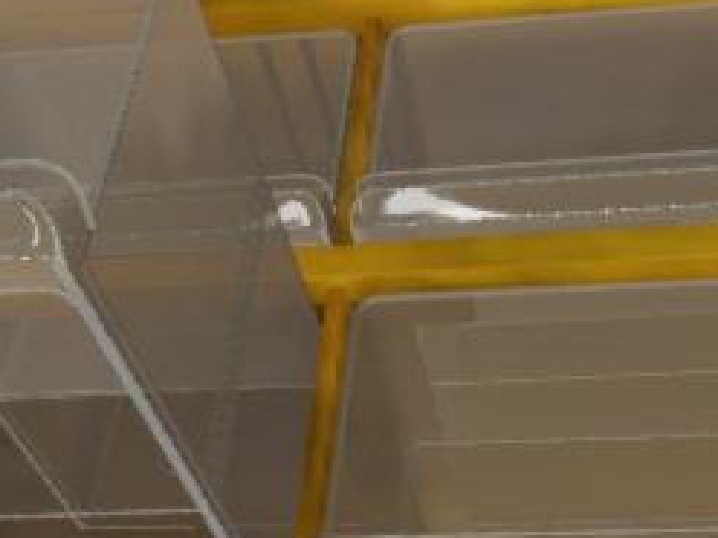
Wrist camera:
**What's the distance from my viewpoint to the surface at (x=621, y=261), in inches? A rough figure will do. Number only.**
11

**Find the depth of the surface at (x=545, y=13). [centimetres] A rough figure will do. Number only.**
35

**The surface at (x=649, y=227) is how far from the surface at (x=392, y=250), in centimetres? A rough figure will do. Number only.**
6

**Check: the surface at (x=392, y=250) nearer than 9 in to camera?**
nope

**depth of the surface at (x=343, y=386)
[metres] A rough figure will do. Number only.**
0.29

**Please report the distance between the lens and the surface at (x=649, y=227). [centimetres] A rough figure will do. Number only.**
29

